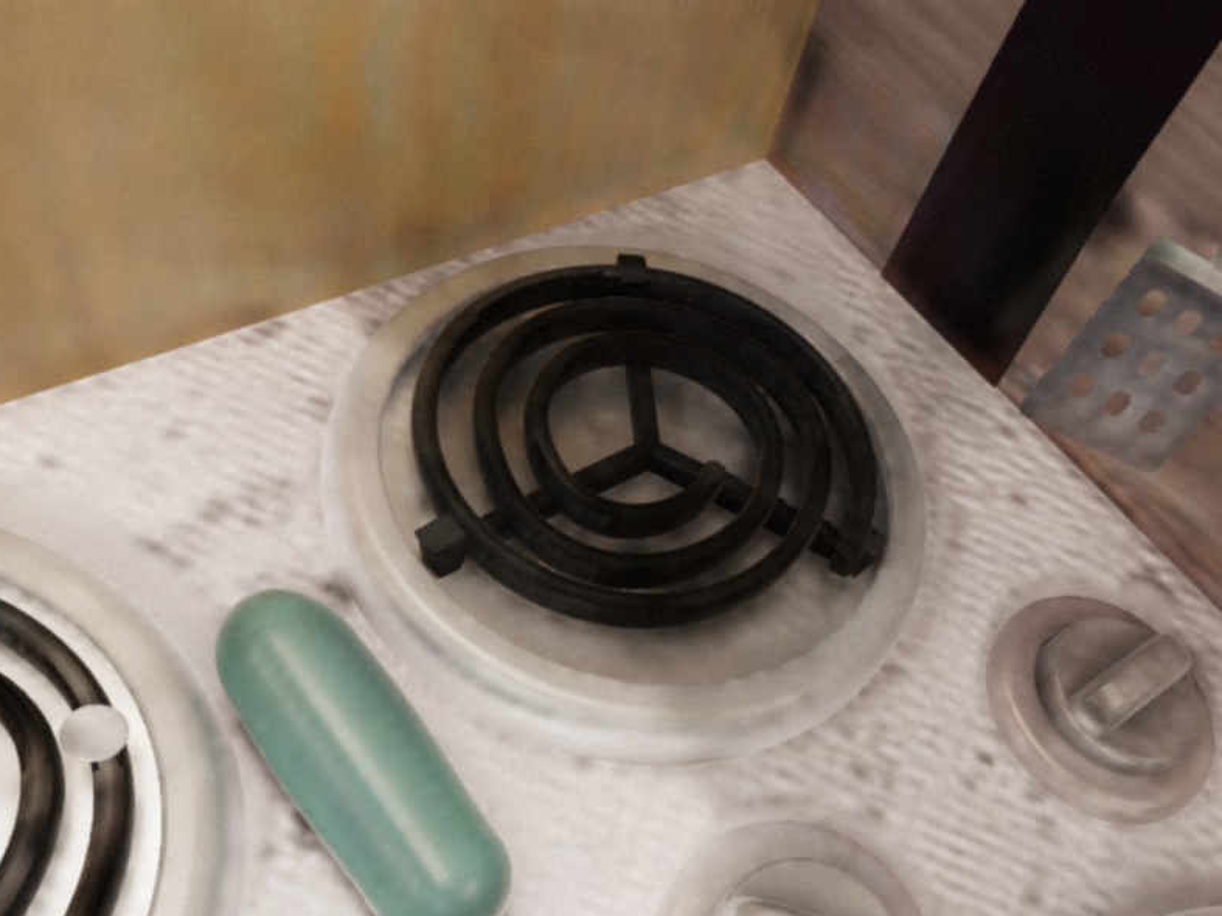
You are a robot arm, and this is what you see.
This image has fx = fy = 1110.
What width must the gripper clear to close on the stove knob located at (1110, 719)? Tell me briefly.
I'd put it at 3.6 cm.
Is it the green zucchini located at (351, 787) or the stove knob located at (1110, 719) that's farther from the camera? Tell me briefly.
The stove knob is farther.
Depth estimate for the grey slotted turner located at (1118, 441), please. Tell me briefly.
21.4 cm.
